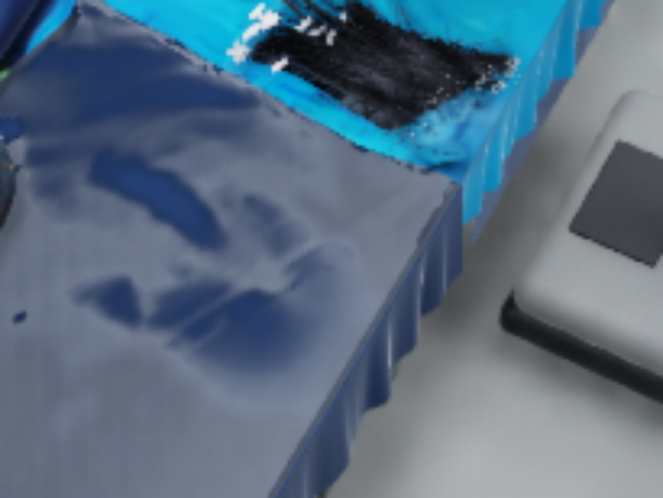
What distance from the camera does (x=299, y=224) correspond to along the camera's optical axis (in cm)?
179.8

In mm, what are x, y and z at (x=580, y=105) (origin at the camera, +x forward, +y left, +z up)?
(2808, -461, 266)

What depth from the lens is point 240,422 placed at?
166.4 cm

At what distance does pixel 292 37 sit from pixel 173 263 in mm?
364

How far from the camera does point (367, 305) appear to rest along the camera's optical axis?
174.3cm

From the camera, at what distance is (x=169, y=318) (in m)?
1.730

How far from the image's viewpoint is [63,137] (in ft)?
6.090

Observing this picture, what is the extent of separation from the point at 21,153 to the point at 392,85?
48.3 centimetres

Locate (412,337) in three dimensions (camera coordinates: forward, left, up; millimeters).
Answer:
(1911, -104, -117)

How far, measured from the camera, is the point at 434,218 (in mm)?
1806

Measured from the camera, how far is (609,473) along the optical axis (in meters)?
2.437

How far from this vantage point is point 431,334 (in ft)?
8.403

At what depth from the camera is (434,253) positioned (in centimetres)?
184.8

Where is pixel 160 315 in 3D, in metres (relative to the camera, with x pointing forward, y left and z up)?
(1.732, 0.206, -0.079)
